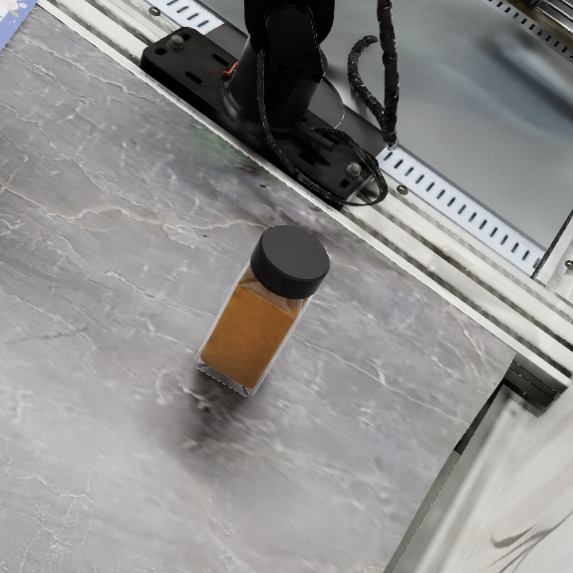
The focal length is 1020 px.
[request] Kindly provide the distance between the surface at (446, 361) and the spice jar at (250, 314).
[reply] 200 mm
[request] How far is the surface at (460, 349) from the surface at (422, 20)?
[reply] 433 mm
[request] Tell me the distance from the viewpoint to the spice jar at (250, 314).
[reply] 597 mm
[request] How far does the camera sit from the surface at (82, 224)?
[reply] 689 mm
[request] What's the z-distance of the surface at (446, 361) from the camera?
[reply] 737 mm
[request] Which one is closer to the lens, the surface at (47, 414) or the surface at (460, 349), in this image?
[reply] the surface at (47, 414)
